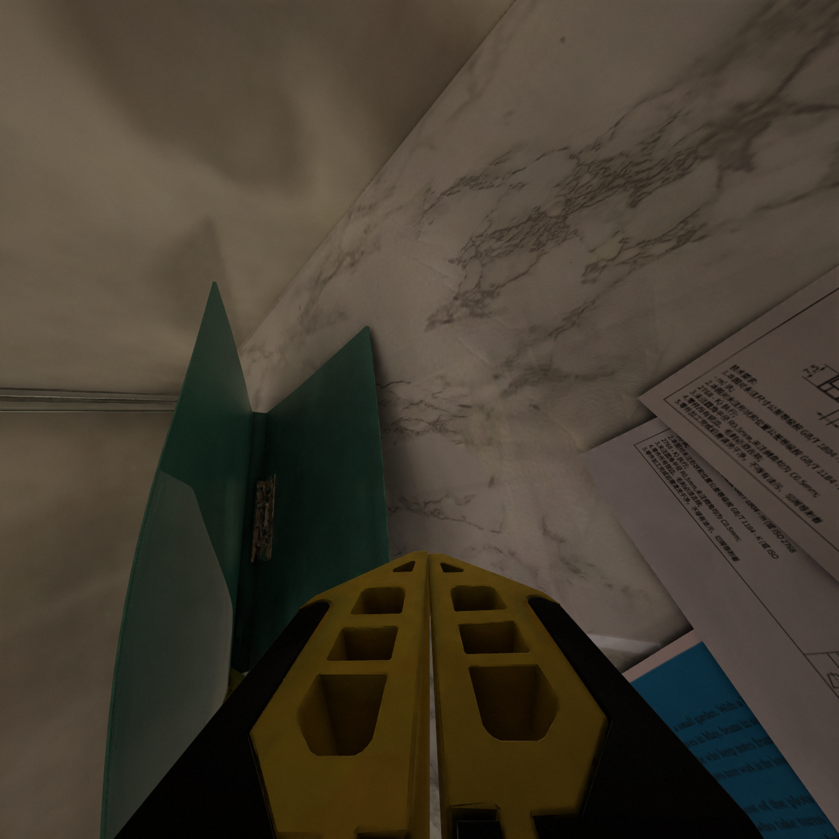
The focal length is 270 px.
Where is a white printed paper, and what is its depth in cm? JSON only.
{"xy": [779, 617], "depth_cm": 11.7}
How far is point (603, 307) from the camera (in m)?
0.157
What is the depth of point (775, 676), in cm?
11.9
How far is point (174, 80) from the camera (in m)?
0.177
